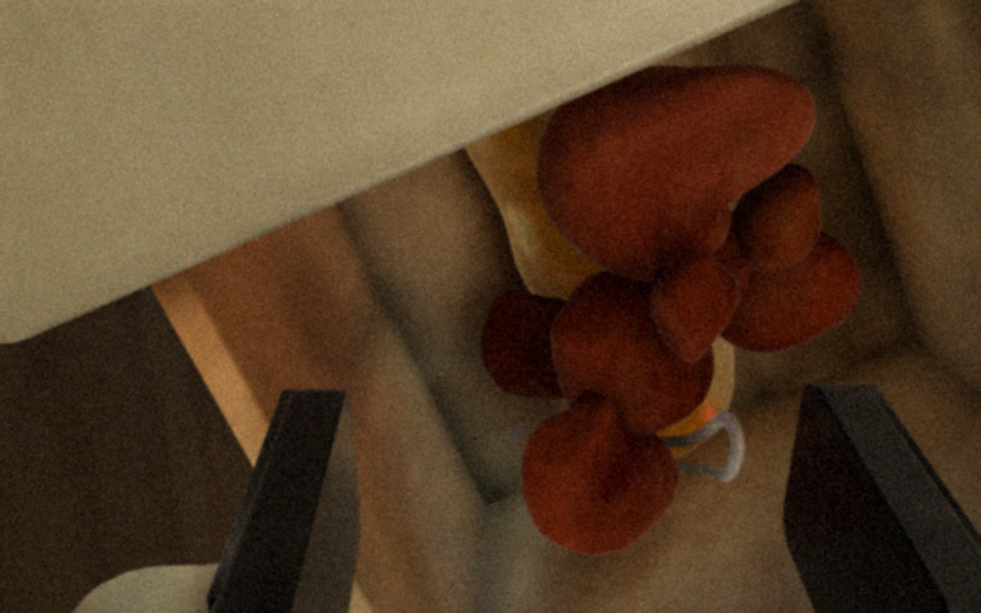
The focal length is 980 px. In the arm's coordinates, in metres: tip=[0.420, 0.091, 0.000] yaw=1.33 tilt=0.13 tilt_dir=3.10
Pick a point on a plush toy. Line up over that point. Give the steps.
Plush toy: at (661, 132)
Going straight down, the gripper lands at: (552, 272)
Gap right in the picture ≈ 0.013 m
Gap up in the picture ≈ 0.033 m
Picture right, in the arm's axes = (cos(yaw), sin(yaw)) = (cos(1.33), sin(1.33)) = (0.238, 0.971)
Picture up, in the arm's axes = (-sin(yaw), cos(yaw)) = (-0.971, 0.238)
Move = gap right × picture right + gap up × picture up = 0.013 × (0.238, 0.971) + 0.033 × (-0.971, 0.238) = (-0.029, 0.020) m
New position = tip + move = (0.420, 0.091) + (-0.029, 0.020) = (0.391, 0.111) m
Distance to move = √((-0.029)² + 0.020²) = 0.035 m
Lined up before moving (within 0.02 m)? 0.035 ≥ 0.02, so no
